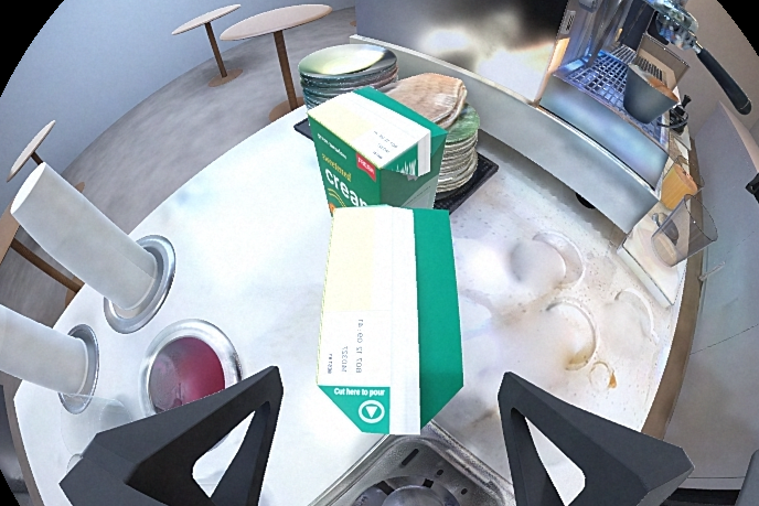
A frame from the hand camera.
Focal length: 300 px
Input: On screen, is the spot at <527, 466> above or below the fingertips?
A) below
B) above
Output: A) below
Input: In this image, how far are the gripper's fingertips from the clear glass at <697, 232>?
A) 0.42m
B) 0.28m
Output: A) 0.42m
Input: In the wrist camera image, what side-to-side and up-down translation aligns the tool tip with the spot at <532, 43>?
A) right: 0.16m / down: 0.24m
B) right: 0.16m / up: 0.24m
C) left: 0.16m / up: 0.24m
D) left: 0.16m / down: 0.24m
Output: B) right: 0.16m / up: 0.24m
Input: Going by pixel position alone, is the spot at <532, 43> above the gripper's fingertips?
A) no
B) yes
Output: B) yes
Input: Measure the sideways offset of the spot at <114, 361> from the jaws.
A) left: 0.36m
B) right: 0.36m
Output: A) left: 0.36m
